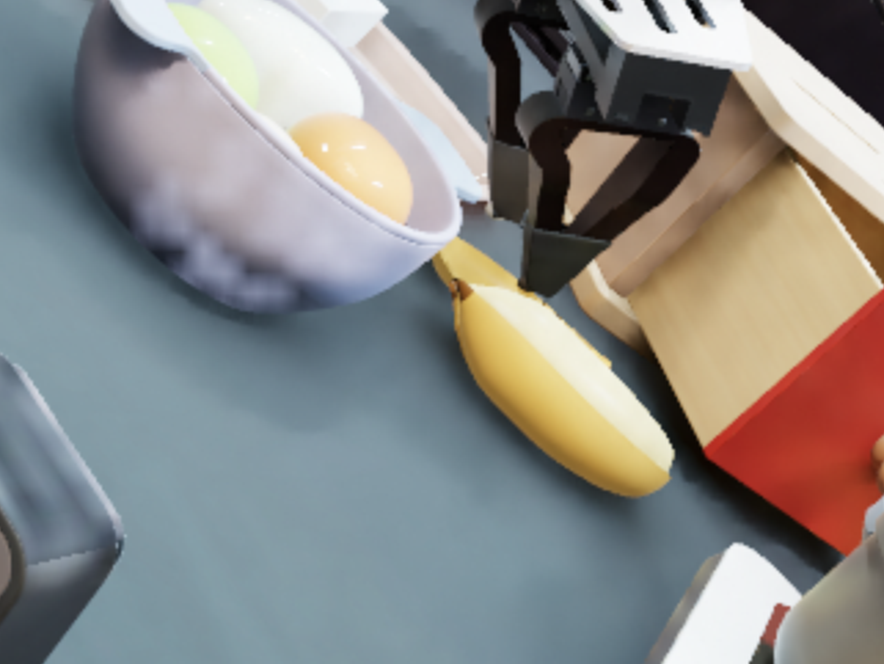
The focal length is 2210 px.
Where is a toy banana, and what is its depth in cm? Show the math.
Pixel: (596, 381)
Edges: (501, 289), (671, 456)
Size in pixels = sqrt((671 - 501)^2 + (456 - 289)^2) = 238 px
True size ≈ 7.7 cm
Depth = focal length * true size / size in pixels = 2210 * 7.7 / 238 = 71.5 cm
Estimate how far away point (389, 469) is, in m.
0.596
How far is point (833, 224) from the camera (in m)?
0.794
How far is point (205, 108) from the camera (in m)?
0.557
